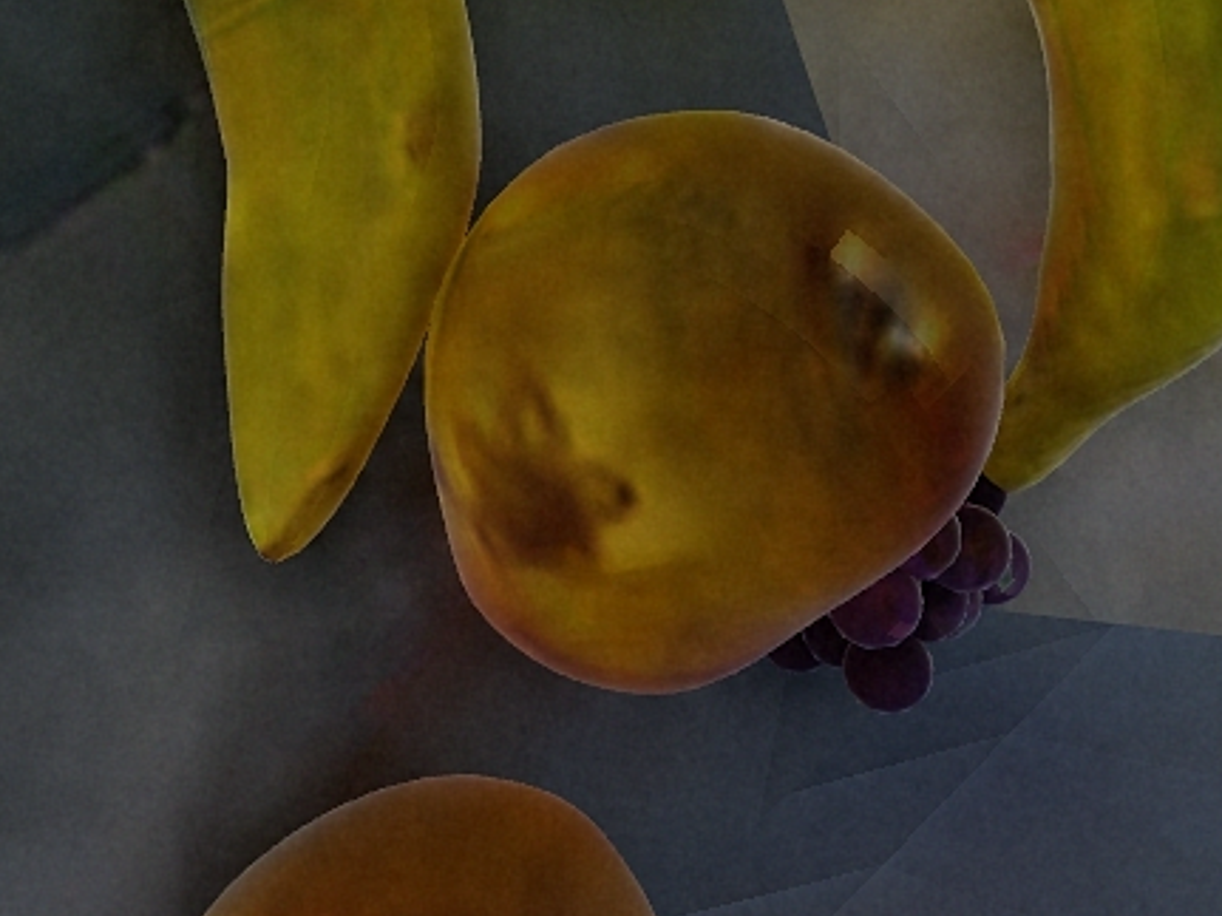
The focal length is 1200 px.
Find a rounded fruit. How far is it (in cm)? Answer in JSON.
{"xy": [698, 497], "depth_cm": 13.0}
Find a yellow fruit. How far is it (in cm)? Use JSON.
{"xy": [284, 1], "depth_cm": 14.4}
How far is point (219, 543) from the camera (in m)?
0.17
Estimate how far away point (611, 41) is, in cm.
21.1
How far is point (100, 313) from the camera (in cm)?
16.1
